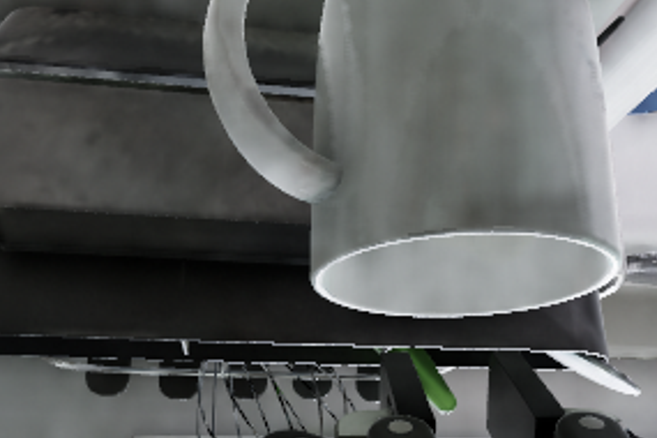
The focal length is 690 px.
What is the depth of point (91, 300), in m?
0.256
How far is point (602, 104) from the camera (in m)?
0.204
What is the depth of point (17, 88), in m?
0.263
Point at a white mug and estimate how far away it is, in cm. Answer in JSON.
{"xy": [429, 118], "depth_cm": 18.2}
